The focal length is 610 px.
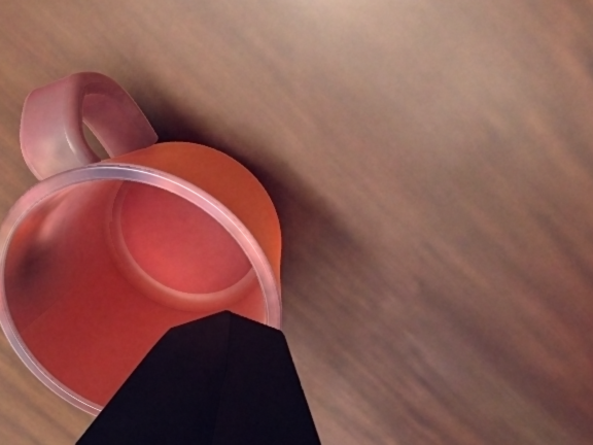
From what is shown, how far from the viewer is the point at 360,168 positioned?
0.480 feet

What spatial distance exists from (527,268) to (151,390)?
0.11 m

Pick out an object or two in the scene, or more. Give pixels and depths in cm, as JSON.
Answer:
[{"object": "orange-red cup", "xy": [128, 238], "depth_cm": 15.8}]

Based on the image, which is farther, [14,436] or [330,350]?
[14,436]

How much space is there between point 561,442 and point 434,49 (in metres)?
0.11

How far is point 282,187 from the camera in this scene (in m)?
0.15

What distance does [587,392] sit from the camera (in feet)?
0.53

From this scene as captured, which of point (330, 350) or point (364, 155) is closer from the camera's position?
point (364, 155)

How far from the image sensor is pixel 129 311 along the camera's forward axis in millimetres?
152

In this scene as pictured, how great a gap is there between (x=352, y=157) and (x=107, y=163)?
0.199 ft

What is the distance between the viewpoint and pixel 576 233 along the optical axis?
0.14m

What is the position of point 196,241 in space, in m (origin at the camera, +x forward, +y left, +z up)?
(0.155, 0.026, -0.005)

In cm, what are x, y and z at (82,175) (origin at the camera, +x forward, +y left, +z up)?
(10.8, 3.8, 0.8)

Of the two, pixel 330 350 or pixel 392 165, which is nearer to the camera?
pixel 392 165

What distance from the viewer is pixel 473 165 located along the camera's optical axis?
142mm

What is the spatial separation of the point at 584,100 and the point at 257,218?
0.251 feet

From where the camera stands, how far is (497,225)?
0.483 feet

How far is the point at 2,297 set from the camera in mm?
121
